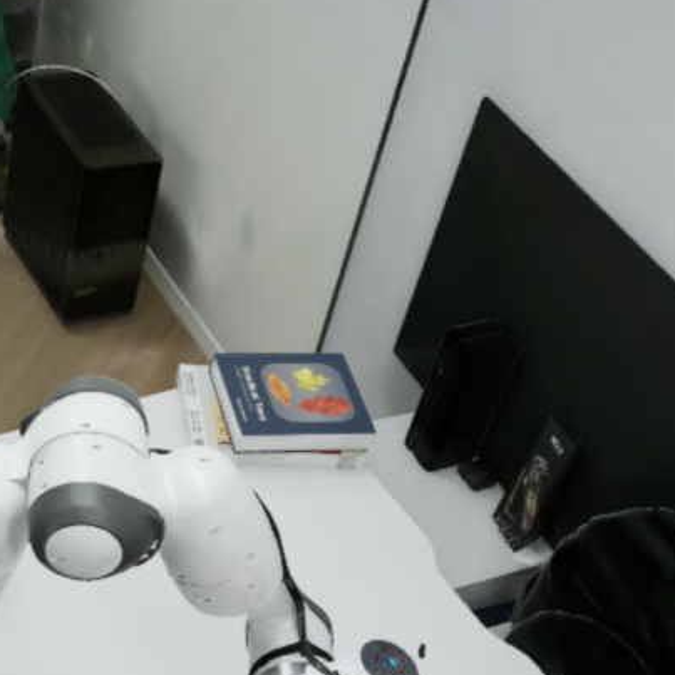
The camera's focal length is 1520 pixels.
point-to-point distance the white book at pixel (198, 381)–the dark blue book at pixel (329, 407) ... 0.23 m.
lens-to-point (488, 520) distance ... 2.80 m.
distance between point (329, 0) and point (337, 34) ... 0.07 m.
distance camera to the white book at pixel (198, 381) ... 2.58 m.
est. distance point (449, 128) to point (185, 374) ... 0.70 m.
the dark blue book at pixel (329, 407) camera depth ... 2.54 m.
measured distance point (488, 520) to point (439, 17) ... 0.92 m.
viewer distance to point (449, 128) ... 2.85 m.
